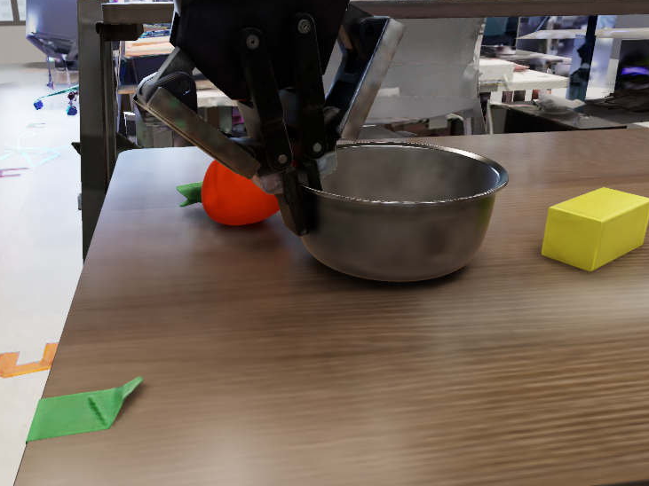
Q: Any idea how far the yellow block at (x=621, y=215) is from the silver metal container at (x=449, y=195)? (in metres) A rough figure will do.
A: 0.09
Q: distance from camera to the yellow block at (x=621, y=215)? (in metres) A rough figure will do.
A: 0.35
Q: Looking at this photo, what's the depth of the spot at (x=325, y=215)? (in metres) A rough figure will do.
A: 0.31
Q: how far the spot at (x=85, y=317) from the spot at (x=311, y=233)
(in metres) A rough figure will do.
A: 0.12
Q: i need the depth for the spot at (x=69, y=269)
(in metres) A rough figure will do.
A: 1.97
